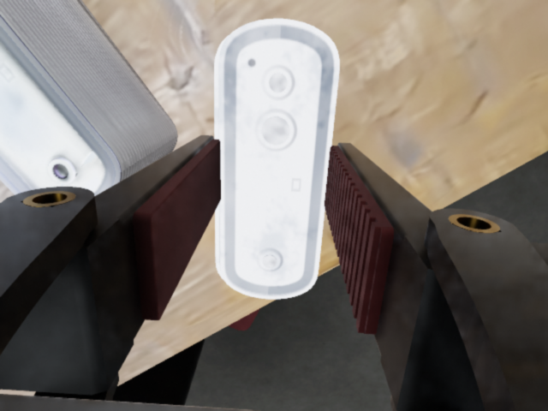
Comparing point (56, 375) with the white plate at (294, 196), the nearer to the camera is point (56, 375).
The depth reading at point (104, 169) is 11.7 cm.
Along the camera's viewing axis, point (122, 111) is 13.4 cm out.
